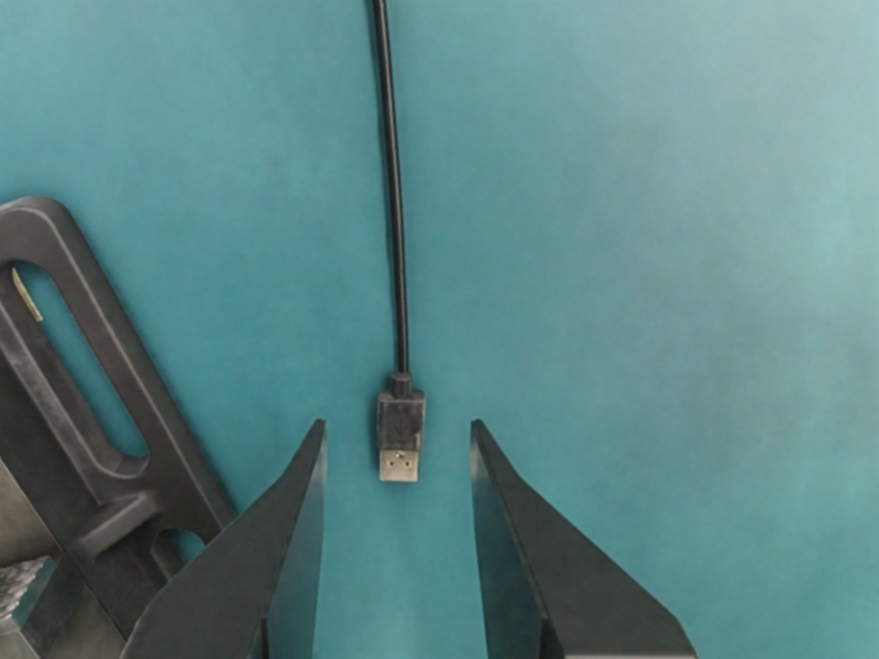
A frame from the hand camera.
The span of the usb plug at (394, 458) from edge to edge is 1.4 centimeters.
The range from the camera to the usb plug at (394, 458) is 20.5 centimeters.
